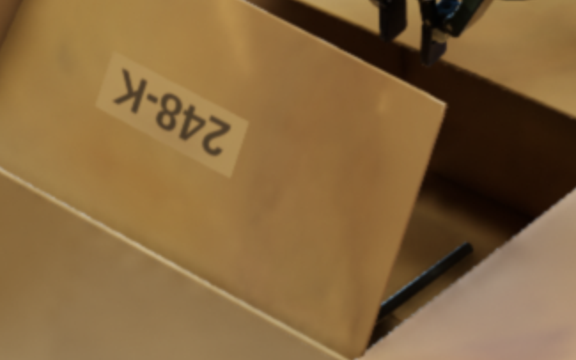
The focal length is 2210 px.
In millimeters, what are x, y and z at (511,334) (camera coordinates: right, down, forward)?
(124, 85, 1228)

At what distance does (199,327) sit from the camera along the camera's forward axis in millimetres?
1352

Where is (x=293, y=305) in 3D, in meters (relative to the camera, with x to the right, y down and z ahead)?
(0.003, 0.073, 1.293)

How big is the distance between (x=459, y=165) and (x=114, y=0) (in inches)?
20.26

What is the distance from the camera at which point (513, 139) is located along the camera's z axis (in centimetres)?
177.2

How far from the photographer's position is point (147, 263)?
4.459ft

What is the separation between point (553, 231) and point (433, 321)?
0.369 feet

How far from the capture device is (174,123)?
135.6cm

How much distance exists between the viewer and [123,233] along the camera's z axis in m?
1.375

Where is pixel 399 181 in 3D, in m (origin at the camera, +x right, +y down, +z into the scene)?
(0.063, 0.001, 1.253)

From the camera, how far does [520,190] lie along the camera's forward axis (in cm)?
179.4

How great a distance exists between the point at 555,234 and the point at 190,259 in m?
0.221

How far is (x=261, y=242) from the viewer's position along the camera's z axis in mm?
1310

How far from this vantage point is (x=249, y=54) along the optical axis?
1.325 m

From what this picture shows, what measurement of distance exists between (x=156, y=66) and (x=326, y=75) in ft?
0.430

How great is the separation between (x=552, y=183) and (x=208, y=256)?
1.654 ft

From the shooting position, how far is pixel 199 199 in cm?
134.1
